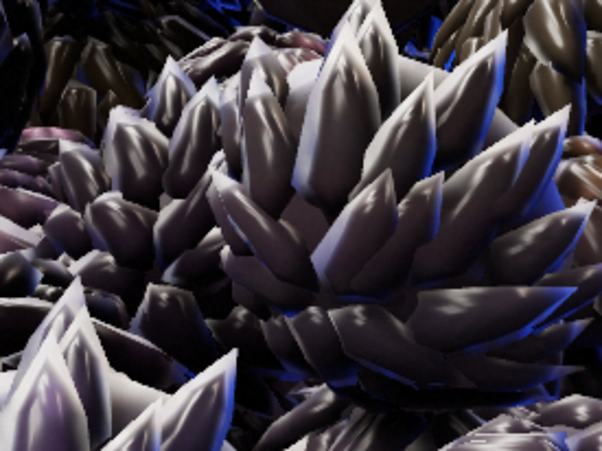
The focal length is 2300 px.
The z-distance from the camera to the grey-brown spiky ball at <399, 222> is 313 mm.
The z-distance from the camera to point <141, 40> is 539 mm.
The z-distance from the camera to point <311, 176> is 319 mm.
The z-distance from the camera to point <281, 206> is 324 mm.
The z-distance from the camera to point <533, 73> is 464 mm.
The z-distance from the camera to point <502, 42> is 324 mm.
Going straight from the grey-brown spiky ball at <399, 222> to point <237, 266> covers 31 mm.
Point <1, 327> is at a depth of 333 mm.
